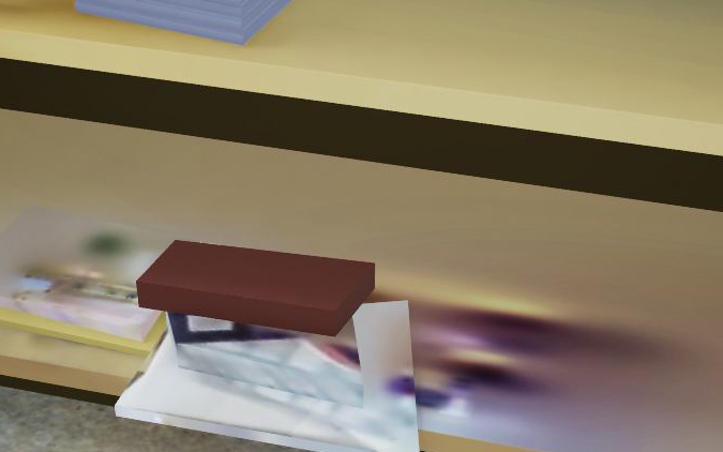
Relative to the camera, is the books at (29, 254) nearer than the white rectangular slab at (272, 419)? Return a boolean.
false
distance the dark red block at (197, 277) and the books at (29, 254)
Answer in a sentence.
My estimate is 198 mm.
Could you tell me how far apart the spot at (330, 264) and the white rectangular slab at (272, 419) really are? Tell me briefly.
Straight line: 152 mm.
